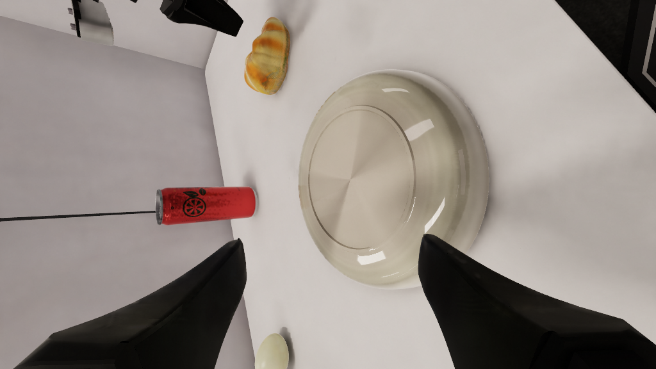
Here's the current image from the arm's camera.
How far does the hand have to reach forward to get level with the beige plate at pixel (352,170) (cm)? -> 12.1
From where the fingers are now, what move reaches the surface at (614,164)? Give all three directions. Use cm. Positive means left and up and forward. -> (-15.0, 3.7, 2.7)
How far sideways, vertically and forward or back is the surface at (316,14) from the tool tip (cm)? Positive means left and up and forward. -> (1.5, 16.5, 27.8)
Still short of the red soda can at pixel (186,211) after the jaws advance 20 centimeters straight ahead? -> yes
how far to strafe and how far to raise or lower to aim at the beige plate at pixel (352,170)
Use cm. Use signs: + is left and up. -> (-2.1, 0.5)
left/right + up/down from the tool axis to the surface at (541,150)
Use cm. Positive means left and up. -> (-13.0, 3.9)
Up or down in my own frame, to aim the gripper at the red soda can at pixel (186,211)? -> down
